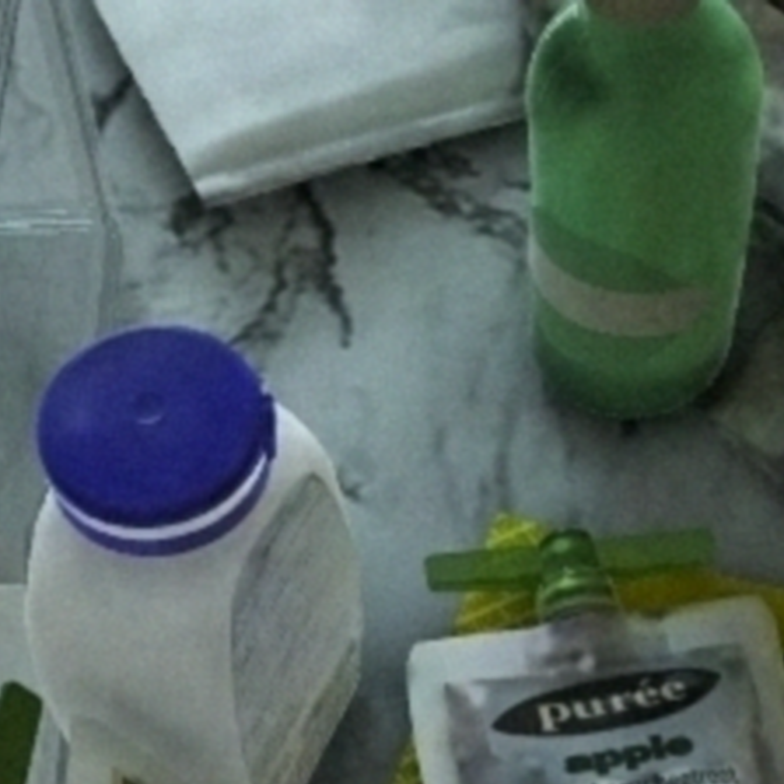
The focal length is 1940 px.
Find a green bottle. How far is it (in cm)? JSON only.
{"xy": [628, 344], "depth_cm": 44.0}
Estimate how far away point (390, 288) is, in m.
0.499
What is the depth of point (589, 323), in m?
0.439
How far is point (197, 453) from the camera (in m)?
0.321
